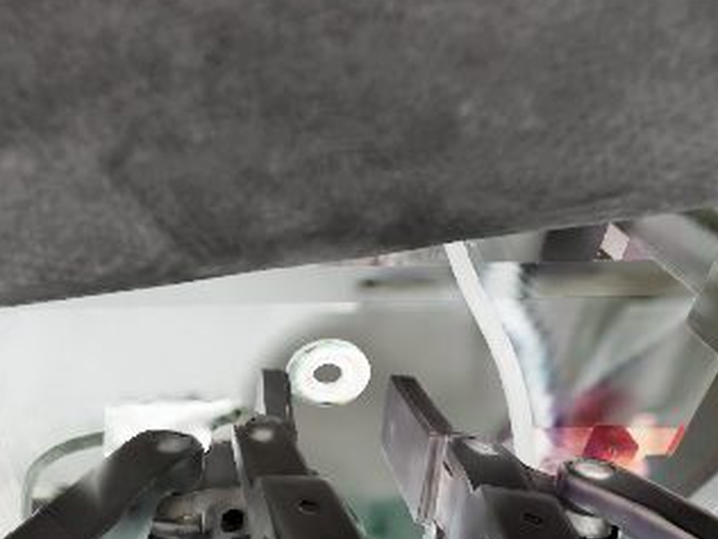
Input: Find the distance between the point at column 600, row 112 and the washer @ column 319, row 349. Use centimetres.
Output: Approx. 9 cm
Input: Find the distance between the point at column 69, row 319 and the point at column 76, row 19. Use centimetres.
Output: Approx. 9 cm
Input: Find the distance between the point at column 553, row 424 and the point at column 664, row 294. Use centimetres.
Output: Approx. 5 cm
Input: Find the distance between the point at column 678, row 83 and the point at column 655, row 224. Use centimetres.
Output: Approx. 9 cm
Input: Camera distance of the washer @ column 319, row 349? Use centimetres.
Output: Approx. 16 cm
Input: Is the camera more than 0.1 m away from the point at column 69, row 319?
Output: Yes
